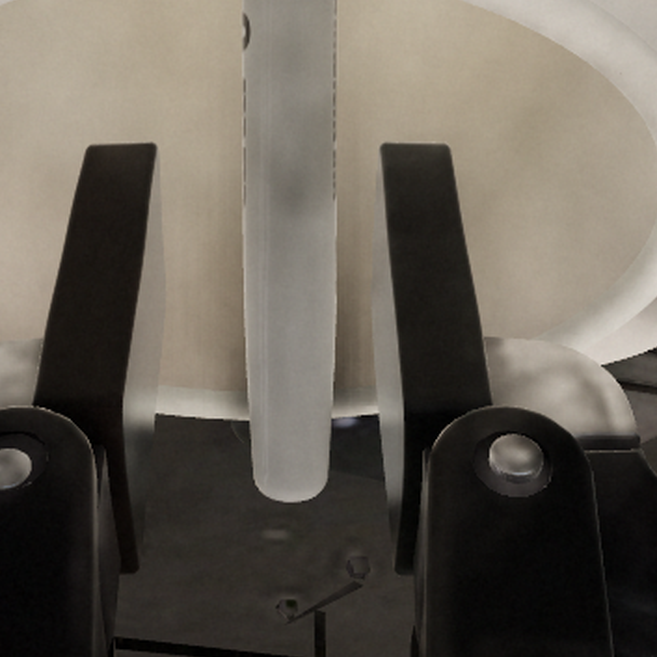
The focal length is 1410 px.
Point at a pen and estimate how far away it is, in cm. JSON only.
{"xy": [294, 268], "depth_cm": 15.9}
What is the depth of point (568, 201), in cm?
16.3
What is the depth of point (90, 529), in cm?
9.8
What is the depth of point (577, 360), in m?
0.12
